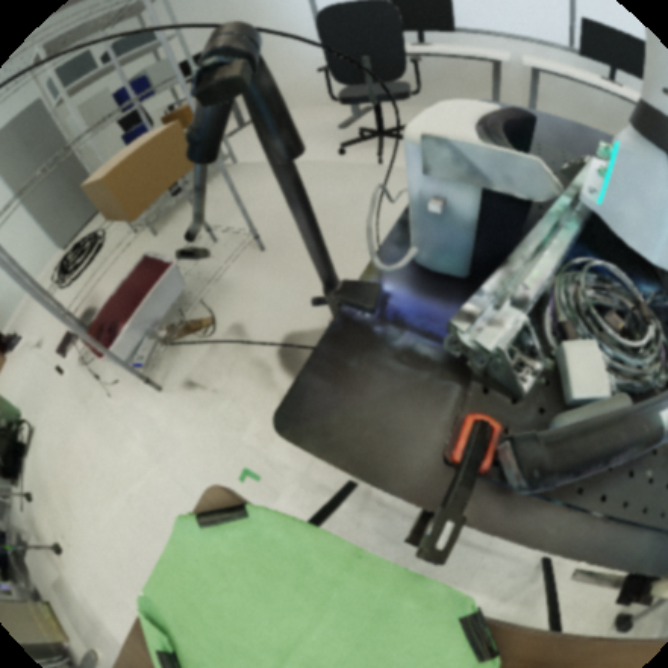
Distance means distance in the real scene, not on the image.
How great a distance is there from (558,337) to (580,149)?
0.564 metres

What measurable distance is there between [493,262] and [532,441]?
0.567 feet

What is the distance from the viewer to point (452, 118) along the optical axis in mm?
206

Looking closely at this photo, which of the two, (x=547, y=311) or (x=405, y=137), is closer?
(x=405, y=137)

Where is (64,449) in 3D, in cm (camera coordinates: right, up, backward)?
(-151.1, -61.7, -113.0)

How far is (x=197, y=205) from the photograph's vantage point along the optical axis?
20.3cm

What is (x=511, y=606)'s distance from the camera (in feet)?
1.680

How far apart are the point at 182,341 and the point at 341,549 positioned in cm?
133.5

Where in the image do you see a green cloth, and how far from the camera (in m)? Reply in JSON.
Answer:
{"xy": [224, 655], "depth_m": 0.137}

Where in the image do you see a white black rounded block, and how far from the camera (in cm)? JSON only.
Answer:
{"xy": [482, 193], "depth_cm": 20.1}

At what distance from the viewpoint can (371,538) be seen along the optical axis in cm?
73.8

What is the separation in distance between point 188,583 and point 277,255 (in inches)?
56.51

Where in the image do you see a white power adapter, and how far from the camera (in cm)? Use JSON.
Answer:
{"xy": [586, 388], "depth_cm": 17.0}

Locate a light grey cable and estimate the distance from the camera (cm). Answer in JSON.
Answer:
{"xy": [403, 261], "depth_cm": 18.4}

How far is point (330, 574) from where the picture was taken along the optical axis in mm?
170

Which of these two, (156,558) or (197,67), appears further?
(156,558)

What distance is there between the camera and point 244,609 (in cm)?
16.2

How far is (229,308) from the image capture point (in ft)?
4.411

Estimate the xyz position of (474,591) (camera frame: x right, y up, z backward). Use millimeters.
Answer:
(399, -732, -575)

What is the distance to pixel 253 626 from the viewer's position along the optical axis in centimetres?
15.3
